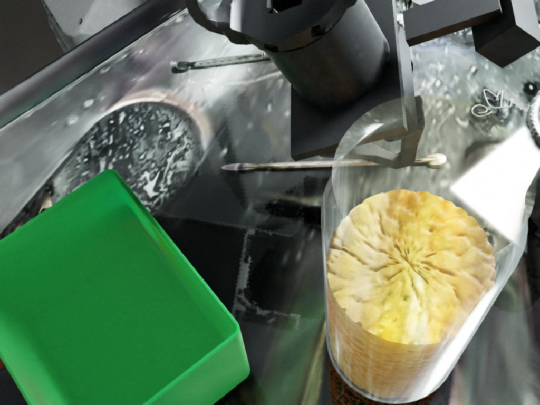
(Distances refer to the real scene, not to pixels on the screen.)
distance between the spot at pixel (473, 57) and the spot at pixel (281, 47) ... 25.0 centimeters
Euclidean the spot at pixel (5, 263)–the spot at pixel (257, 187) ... 17.7 centimeters
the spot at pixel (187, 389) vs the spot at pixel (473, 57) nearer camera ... The spot at pixel (187, 389)
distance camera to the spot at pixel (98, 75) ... 54.6 centimeters
